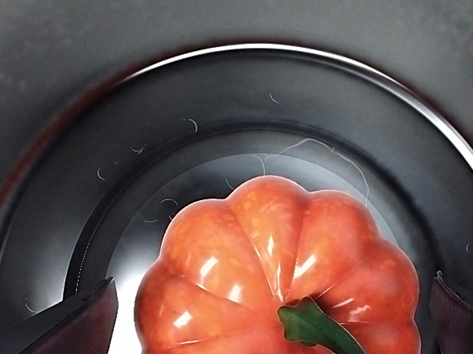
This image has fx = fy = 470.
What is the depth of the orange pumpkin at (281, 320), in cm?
11.6
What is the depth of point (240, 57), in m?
0.177
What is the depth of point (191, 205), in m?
0.126
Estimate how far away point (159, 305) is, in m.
0.111
